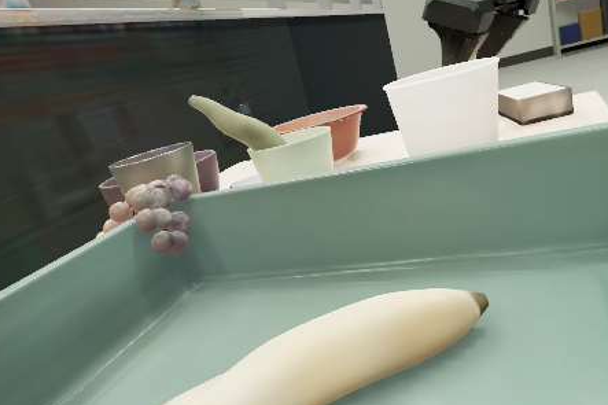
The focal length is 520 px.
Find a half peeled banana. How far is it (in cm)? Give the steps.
Location: (324, 354)
Edges: (288, 330), (330, 402)
Span in pixels = √((330 − 288)² + (402 − 330)²) = 83 px
Actual span ≈ 3.4 cm
Distance = focal length × actual span / span in pixels = 520 × 3.4 / 83 = 21.3 cm
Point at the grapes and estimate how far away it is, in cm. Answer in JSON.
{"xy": [181, 188], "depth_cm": 38.6}
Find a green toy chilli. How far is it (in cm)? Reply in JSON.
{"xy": [272, 139], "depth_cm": 45.9}
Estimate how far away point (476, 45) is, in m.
0.534
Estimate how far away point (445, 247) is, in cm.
32.5
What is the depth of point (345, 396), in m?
0.226
